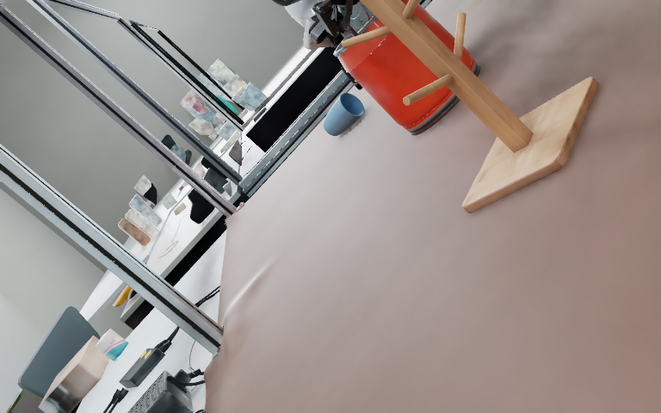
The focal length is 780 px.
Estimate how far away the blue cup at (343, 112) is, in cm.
208.0
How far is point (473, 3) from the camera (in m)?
1.945
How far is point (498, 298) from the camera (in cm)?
74.1
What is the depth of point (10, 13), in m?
2.433
